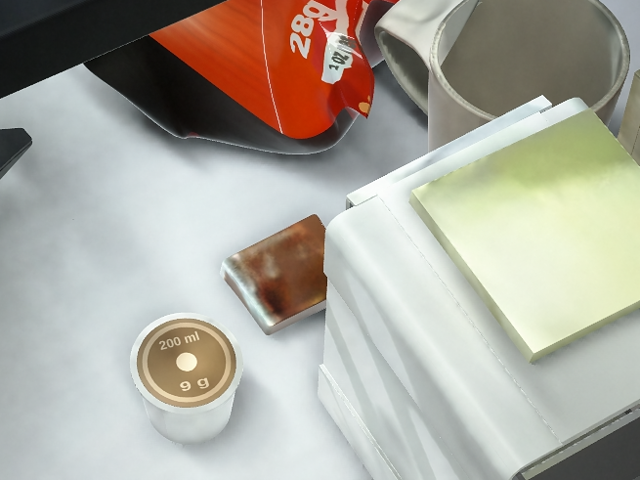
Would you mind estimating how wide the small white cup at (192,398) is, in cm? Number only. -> 4
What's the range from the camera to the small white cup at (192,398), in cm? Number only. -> 73
